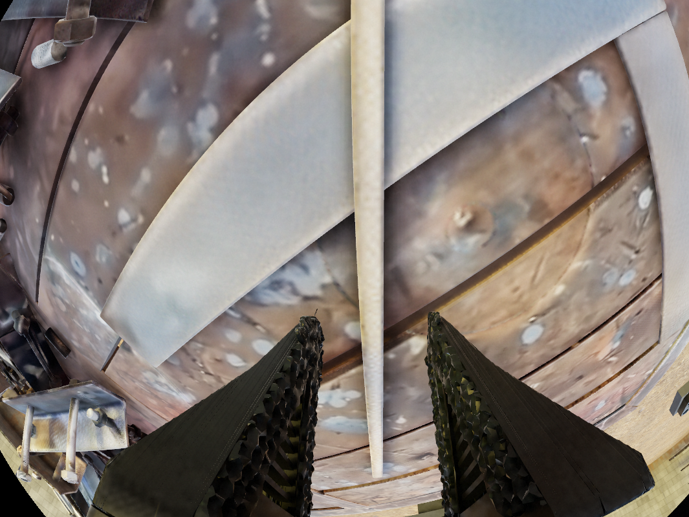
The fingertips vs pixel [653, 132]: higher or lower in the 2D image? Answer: lower
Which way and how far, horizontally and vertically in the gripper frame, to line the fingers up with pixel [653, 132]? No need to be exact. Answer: 4 inches to the right and 3 inches up
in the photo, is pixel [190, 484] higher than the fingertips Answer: no
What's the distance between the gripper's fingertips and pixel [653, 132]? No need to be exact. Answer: 5 inches
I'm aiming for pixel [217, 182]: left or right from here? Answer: left
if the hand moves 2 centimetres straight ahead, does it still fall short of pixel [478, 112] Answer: no
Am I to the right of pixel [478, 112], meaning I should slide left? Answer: no
